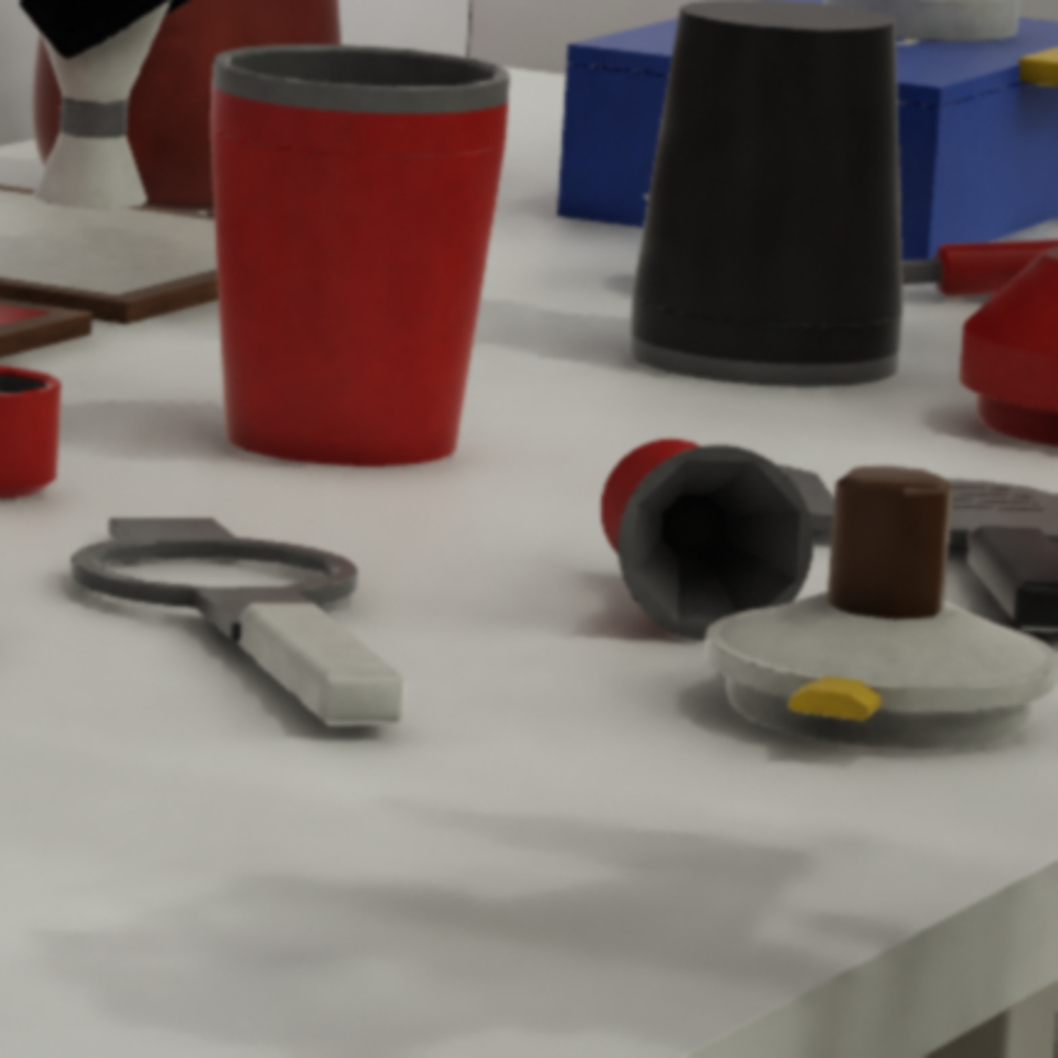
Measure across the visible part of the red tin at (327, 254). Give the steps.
Physical span ≈ 6.4 cm
Edges: (216, 247), (485, 264)
Span in pixels = √((485 - 216)² + (264 - 247)²) = 270 px
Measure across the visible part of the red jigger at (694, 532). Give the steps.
Physical span ≈ 4.1 cm
Edges: (621, 564), (798, 488)
Span in pixels = √((798 - 621)² + (564 - 488)²) = 193 px
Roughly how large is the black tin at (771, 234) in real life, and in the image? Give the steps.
Physical span ≈ 10.4 cm
Edges: (762, 385), (787, 0)
Span in pixels = √((787 - 762)² + (385 - 0)²) = 386 px
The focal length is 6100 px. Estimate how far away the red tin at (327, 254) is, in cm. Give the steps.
Distance = focal length · physical span / span in pixels = 6100 · 6.4 / 270 = 144.6 cm
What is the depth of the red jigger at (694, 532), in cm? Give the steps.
Distance = focal length · physical span / span in pixels = 6100 · 4.1 / 193 = 129.6 cm
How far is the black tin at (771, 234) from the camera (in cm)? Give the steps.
Distance = focal length · physical span / span in pixels = 6100 · 10.4 / 386 = 164.4 cm
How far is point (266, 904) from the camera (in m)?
1.076
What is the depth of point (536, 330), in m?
1.639
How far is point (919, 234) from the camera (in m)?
1.768
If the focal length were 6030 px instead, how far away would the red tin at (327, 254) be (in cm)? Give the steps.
Distance = focal length · physical span / span in pixels = 6030 · 6.4 / 270 = 142.9 cm
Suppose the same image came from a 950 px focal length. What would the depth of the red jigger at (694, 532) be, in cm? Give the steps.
Distance = focal length · physical span / span in pixels = 950 · 4.1 / 193 = 20.2 cm
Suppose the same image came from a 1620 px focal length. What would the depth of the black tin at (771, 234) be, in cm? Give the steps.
Distance = focal length · physical span / span in pixels = 1620 · 10.4 / 386 = 43.6 cm
